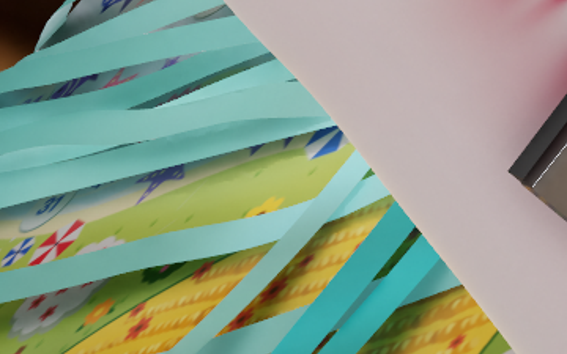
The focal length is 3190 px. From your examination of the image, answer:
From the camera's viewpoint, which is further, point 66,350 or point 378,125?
point 66,350

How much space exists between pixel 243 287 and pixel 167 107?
0.133m

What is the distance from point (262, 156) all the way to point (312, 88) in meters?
0.370

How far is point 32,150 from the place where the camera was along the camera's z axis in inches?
37.55

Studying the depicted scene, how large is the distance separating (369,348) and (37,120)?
0.289m

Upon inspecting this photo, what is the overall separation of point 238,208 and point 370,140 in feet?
1.158

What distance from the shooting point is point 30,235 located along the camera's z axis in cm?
90.2

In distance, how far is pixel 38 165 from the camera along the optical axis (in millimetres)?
938

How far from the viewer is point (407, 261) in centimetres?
70.1

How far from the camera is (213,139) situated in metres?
0.850

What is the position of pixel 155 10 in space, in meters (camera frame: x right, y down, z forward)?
(-0.038, -0.050, 0.953)

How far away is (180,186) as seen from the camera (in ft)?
2.799

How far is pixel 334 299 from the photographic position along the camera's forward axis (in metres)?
0.708

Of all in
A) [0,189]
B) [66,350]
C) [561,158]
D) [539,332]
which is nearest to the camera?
[561,158]

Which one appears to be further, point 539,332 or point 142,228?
point 142,228

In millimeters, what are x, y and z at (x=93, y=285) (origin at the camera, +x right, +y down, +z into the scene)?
(-50, 28, 836)

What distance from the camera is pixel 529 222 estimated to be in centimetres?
45.4

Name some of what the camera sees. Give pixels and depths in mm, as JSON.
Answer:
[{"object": "teal strip", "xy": [355, 340], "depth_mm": 678}, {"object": "light blue strip", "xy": [243, 291], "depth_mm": 746}]
